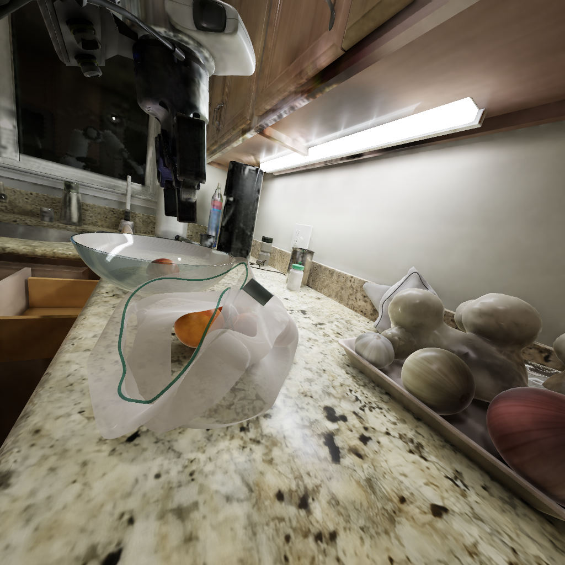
depth of the onion at (426, 380) (cm) = 25.7
the white bag at (237, 348) distance to camera (cm) = 20.4
camera range to the grey soap bottle at (68, 216) (cm) = 97.9
the tall black box at (244, 190) depth from viewpoint (cm) = 92.2
spatial distance the tall black box at (244, 190) to the onion at (426, 380) (cm) = 90.5
greater camera distance (the surface at (289, 15), the surface at (198, 16)) = surface at (289, 15)
